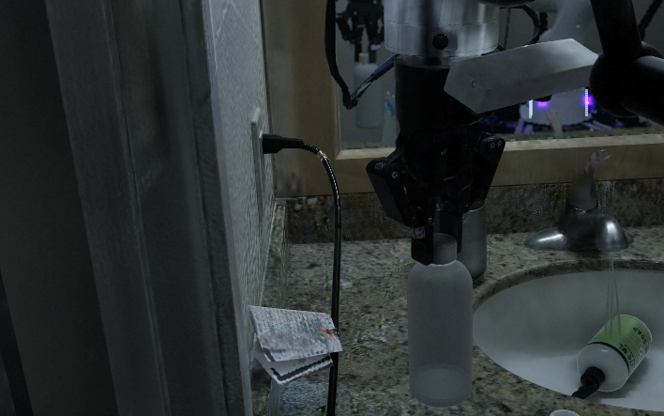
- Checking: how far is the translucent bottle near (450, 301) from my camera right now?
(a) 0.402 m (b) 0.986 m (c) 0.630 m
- (c)
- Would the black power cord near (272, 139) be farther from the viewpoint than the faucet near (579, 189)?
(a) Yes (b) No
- (b)
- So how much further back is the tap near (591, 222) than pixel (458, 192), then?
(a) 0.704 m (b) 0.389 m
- (b)
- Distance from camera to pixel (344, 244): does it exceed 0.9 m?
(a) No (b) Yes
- (b)
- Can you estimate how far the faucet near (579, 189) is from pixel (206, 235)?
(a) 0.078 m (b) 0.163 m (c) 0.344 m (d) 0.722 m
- (d)
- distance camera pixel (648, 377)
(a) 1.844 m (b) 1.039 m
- (b)
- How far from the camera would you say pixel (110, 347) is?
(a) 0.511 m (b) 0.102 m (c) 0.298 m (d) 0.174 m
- (a)
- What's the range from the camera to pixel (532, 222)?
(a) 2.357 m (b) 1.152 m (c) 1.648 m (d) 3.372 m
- (b)
